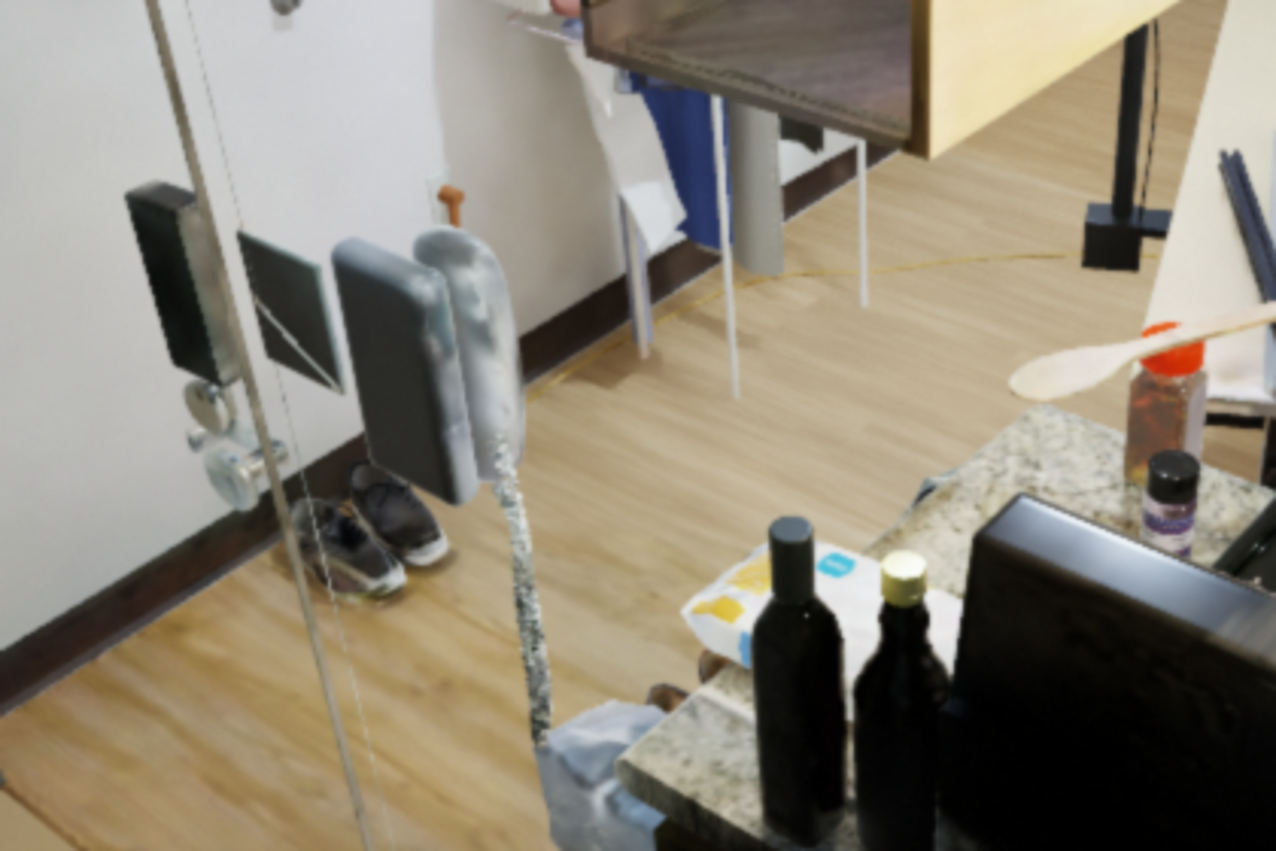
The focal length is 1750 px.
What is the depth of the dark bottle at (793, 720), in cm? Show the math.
Real span ≈ 6.3 cm
Endpoints: (756, 723), (847, 718)
Span in pixels = √((847 − 756)² + (723 − 718)²) = 91 px
Distance from the camera = focal length × real span ÷ span in pixels = 1750 × 6.3 ÷ 91 = 121.2 cm
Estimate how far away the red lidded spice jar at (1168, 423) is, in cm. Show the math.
Real span ≈ 6.7 cm
Endpoints: (1127, 420), (1202, 426)
Span in pixels = √((1202 − 1127)² + (426 − 420)²) = 75 px
Distance from the camera = focal length × real span ÷ span in pixels = 1750 × 6.7 ÷ 75 = 156.3 cm
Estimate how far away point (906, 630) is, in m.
1.14
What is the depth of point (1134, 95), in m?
2.06
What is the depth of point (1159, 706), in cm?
97.6
